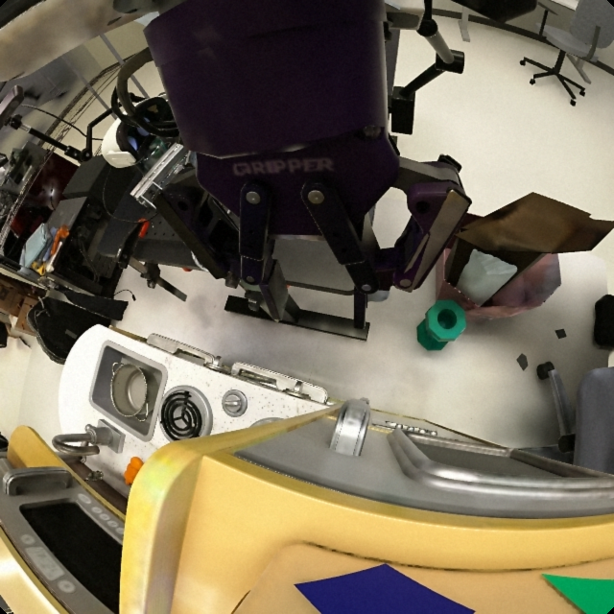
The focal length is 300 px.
Looking at the brown carton near (535,226) and the packing paper near (475,277), what sits nearer the lens is the brown carton.
By my estimate, the surface at (116,497) is 49.1 cm from the camera.
From the packing paper near (475,277) to the silver metal pot near (129,399) it is 98.4 cm.
Between the silver metal pot near (129,399) and the surface at (201,603), the one that lies farther from the camera is the silver metal pot near (129,399).
